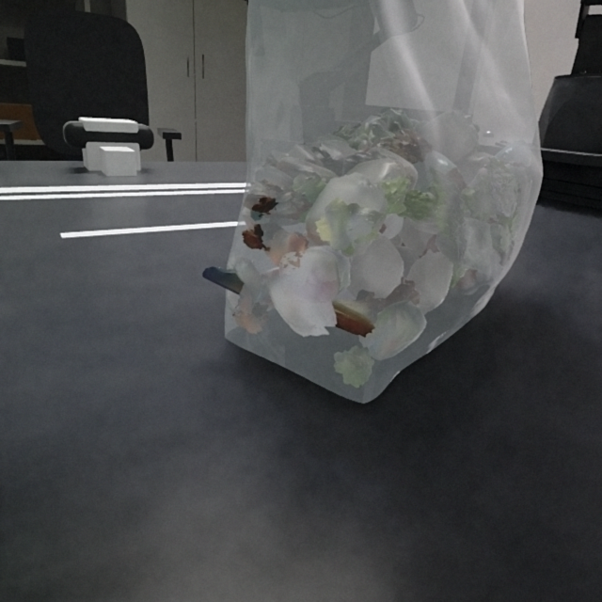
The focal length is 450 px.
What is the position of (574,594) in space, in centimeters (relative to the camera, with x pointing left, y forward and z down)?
(-4.8, 8.0, 5.2)

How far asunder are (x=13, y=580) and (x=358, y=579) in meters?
0.058

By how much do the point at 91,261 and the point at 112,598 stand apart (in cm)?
17.5

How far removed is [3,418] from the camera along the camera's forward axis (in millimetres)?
112

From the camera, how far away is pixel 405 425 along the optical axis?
0.393 feet

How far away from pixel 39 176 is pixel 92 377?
0.373 m

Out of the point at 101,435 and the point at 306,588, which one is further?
the point at 101,435

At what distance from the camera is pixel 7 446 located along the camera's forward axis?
0.103m

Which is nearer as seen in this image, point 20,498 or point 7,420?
point 20,498

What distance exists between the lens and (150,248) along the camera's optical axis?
24.4cm

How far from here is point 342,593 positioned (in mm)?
77

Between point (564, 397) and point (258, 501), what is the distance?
0.329ft

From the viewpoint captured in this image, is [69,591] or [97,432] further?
[97,432]

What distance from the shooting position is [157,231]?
0.906 feet

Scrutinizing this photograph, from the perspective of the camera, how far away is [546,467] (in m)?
0.109

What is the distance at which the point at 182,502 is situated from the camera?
0.092 m

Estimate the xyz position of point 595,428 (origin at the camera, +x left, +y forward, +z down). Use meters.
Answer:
(-0.081, 0.124, 0.035)

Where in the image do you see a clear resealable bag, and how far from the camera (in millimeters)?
[451,186], 112 millimeters
